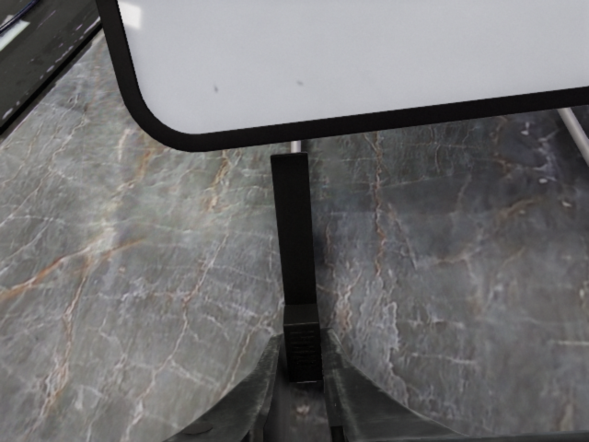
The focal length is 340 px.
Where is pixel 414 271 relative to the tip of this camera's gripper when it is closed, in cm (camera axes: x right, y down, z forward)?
(5.4, -1.9, 2.6)

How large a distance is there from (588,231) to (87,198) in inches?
10.28

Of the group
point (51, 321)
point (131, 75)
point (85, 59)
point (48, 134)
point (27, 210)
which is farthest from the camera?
point (85, 59)

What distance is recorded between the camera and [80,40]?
0.239 metres

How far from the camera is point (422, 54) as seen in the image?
103 millimetres

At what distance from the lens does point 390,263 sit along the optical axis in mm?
164

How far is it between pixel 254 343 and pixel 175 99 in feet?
0.348

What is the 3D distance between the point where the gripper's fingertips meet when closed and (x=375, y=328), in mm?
37

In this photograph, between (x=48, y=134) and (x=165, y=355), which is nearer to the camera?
(x=165, y=355)

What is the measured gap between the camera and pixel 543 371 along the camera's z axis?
14.2 cm

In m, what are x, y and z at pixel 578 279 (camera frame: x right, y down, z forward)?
(0.131, 0.027, 0.157)

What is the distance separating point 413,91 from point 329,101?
0.027 m

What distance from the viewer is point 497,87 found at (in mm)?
107

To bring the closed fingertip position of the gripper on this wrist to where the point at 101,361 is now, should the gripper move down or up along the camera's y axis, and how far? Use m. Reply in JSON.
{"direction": "down", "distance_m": 0.020}

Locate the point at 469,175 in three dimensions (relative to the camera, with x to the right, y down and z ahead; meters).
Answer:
(0.094, -0.025, 0.182)

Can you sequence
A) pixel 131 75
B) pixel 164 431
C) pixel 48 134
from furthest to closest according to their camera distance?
pixel 48 134, pixel 164 431, pixel 131 75

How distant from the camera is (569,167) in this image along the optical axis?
181 mm

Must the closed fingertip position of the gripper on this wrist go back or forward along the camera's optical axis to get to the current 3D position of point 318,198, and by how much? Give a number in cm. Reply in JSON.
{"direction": "forward", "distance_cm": 4.5}

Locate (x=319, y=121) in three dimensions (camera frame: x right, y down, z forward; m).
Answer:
(0.008, -0.032, 0.107)

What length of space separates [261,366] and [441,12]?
121mm

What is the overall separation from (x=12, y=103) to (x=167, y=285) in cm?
16.8

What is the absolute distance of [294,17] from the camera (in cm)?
9.9

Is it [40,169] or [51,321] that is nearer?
[51,321]

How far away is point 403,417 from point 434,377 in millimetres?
92

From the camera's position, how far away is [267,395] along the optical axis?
8.7cm

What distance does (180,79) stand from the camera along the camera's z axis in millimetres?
103

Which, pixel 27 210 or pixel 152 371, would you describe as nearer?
pixel 152 371
